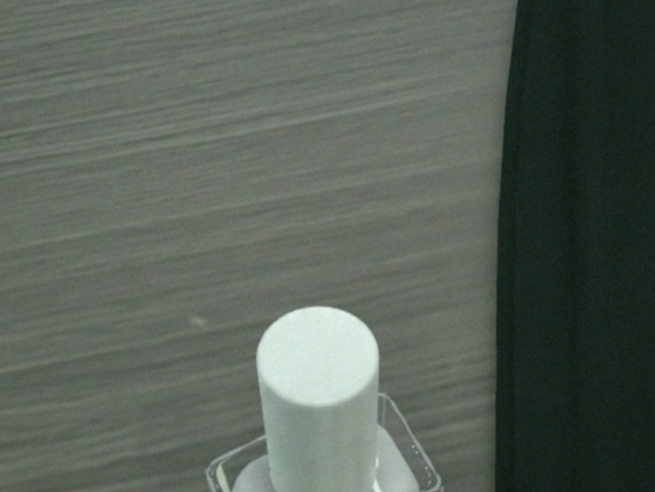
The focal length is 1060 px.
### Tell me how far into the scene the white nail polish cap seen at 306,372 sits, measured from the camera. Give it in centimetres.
13.4 centimetres

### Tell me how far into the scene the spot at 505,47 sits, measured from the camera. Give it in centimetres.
27.6 centimetres

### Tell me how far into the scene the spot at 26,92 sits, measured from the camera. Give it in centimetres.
26.8 centimetres

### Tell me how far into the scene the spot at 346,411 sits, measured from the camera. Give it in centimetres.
13.4 centimetres

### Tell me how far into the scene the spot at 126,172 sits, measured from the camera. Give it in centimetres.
24.8 centimetres

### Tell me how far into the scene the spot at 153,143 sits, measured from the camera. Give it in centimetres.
25.5 centimetres

